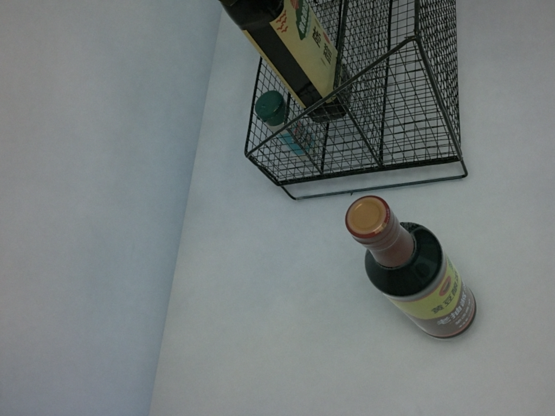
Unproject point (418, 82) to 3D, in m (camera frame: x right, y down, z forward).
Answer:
(0.185, -0.165, 0.669)

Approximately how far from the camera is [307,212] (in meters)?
0.67

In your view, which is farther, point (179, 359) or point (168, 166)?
point (168, 166)

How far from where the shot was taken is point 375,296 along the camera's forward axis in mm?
572

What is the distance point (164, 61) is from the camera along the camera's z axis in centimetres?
78.3

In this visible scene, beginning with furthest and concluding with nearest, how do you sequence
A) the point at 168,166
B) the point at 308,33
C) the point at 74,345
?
the point at 168,166 → the point at 74,345 → the point at 308,33

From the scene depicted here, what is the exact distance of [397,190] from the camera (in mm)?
616

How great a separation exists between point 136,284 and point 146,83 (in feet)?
0.95

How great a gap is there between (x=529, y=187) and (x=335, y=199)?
0.22 metres

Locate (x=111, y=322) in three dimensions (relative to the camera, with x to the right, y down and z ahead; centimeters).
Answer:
(-20.2, 14.0, 62.1)

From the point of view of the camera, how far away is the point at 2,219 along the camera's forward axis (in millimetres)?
515

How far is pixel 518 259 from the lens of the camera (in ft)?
1.69

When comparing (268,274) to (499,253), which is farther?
(268,274)

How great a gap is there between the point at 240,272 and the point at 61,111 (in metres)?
0.30

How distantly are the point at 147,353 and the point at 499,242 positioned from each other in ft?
1.48

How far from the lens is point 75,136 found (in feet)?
2.01

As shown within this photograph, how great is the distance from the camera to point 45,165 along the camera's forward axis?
1.866 ft
